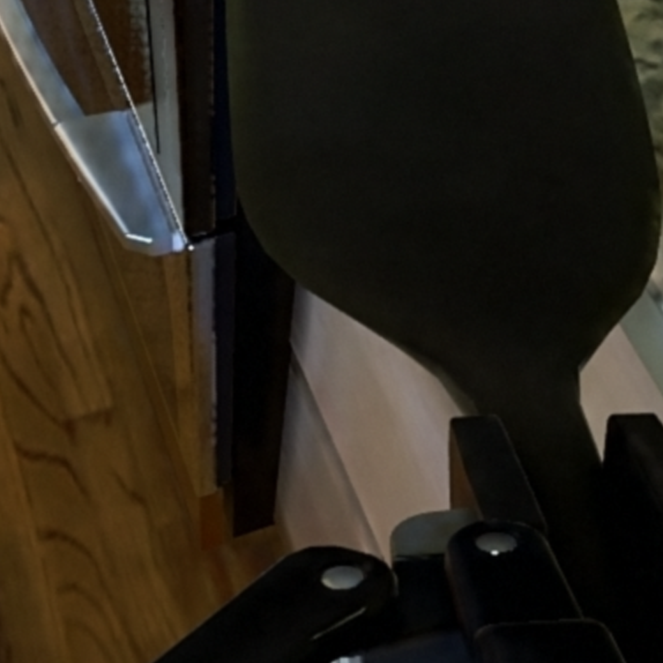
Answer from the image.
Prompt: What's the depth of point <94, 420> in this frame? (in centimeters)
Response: 126.2 cm.

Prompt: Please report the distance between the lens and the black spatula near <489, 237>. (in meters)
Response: 0.218 m.

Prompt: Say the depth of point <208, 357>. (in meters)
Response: 0.822 m.

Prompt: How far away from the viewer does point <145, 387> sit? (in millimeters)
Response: 1291 mm.

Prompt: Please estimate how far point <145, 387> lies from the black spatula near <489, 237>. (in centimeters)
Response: 110.5 cm.

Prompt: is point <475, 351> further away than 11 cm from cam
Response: Yes.

